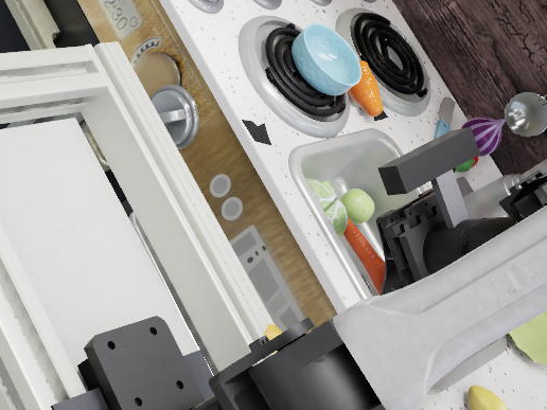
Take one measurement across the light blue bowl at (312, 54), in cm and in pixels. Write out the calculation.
Physical span: about 7.1 cm
Opposite edges: (299, 34), (351, 86)
Apparent span = sqrt((351 - 299)^2 + (86 - 34)^2) = 74 px
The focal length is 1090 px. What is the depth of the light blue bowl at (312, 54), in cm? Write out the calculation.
Distance = focal length * physical span / apparent span = 1090 * 7.1 / 74 = 104.6 cm
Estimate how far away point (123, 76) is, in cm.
88.5
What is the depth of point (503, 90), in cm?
122.4
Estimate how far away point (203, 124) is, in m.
1.000
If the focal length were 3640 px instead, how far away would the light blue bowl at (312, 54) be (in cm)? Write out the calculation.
Distance = focal length * physical span / apparent span = 3640 * 7.1 / 74 = 349.2 cm
